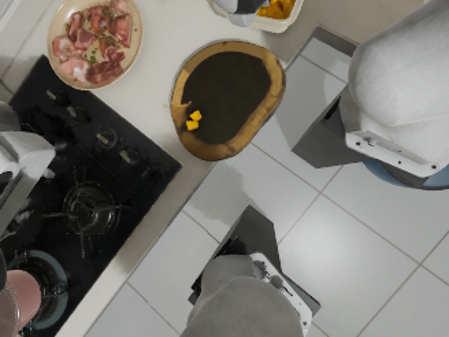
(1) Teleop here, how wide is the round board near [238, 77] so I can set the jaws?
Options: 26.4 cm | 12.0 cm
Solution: 26.4 cm
